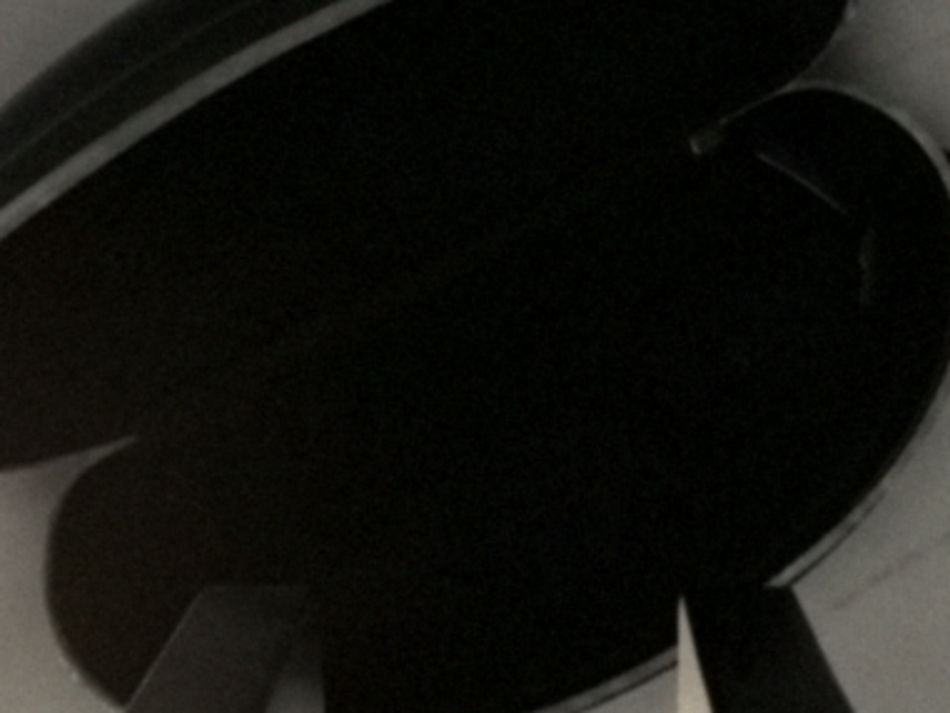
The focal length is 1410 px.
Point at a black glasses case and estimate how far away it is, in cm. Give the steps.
Location: (317, 258)
Opposite edges: (49, 508), (877, 94)
Size in pixels = √((877 - 49)² + (508 - 94)²) = 926 px
True size ≈ 15.3 cm
Distance from the camera = focal length · true size / size in pixels = 1410 · 15.3 / 926 = 23.3 cm
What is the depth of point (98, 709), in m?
0.27
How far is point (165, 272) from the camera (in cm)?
23.4
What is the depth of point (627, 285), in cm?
24.5
